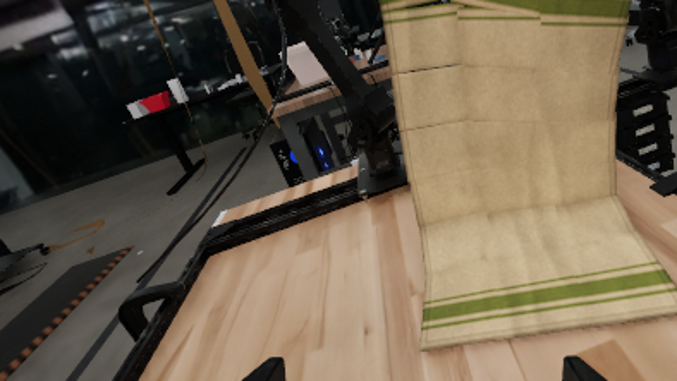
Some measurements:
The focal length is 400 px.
<question>Check whether the tea towel seen at [530, 69] lies at a greater depth than the surface at [643, 330]. (Y/N)</question>
<answer>Y</answer>
<question>I need to know if the surface at [258, 345] is closer than 74 cm to the camera. (Y/N)</question>
<answer>Y</answer>
<question>Estimate the camera's range to the surface at [676, 285]. Answer in cm.</question>
<answer>35.3 cm</answer>
<question>Need depth of the surface at [210, 292] from the camera. Answer in cm.</question>
<answer>73.8 cm</answer>
